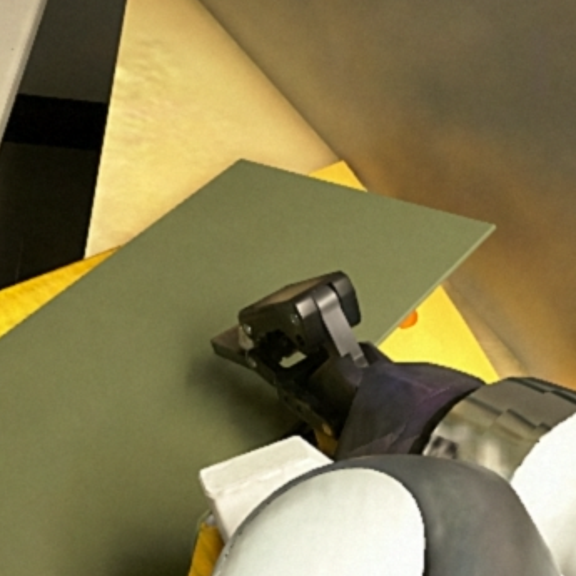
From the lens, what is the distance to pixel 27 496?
2.181 feet

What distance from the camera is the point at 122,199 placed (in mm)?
861

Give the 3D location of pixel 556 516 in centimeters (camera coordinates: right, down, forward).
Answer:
(8.4, 7.1, 44.1)

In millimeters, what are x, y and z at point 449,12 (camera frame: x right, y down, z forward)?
(82, -139, 732)

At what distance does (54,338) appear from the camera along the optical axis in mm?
771

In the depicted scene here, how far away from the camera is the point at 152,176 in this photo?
87.4 cm

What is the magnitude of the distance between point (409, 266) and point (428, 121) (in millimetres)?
105

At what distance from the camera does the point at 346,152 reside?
0.884m

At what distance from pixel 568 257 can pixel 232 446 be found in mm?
211

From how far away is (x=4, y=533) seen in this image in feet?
2.126

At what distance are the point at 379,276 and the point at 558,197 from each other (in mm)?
98

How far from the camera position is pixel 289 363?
0.690m

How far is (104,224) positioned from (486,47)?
257 millimetres

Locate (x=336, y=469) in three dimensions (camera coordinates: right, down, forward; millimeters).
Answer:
(13, 47, 371)

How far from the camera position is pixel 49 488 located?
2.182 ft

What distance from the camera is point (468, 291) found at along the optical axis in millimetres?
838

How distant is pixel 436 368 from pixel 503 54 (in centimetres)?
22.2
